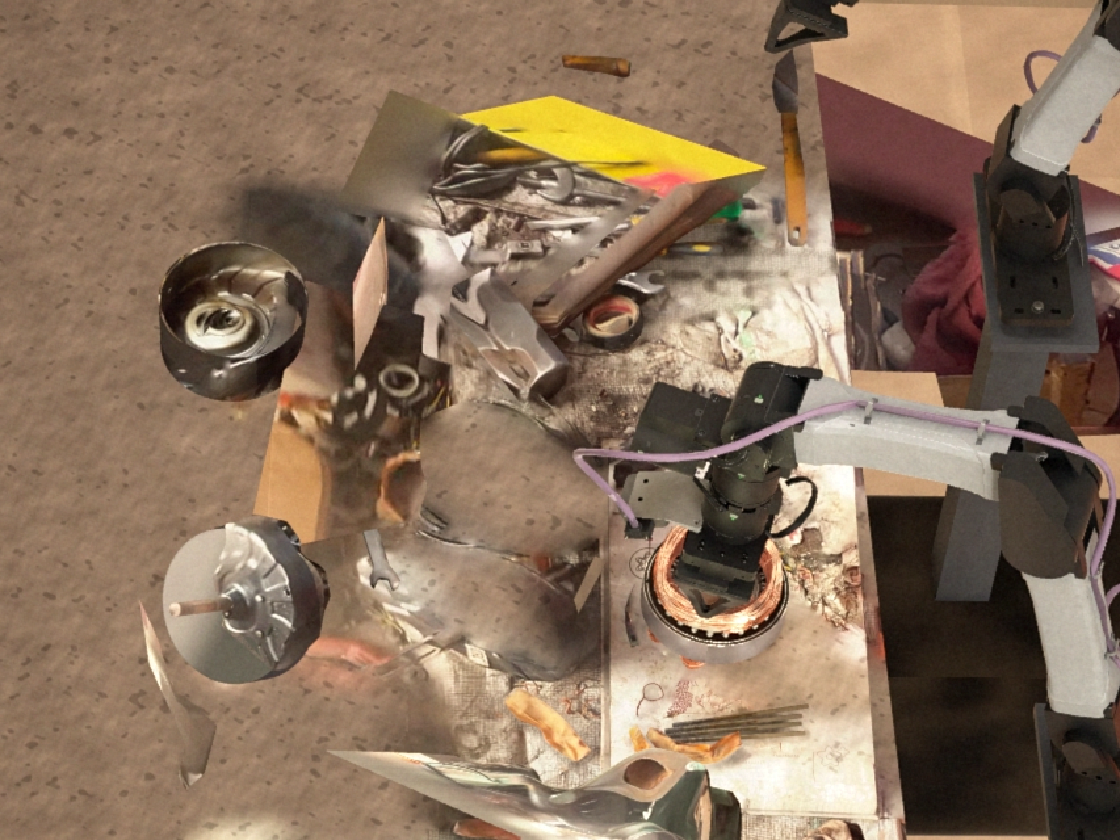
(1) Tell me the width of the grey motor cover near (264, 589) in the real world.
A: 0.11 meters
B: 0.08 meters
C: 0.15 meters
Solution: C
(2) Compute the depth of the black motor housing cup near (248, 324) in camera coordinates.
A: 4.79 meters
B: 2.33 meters
Solution: A
(3) the depth at the flat yellow panel near (670, 164)?
A: 4.89 meters
B: 3.16 meters
Solution: A
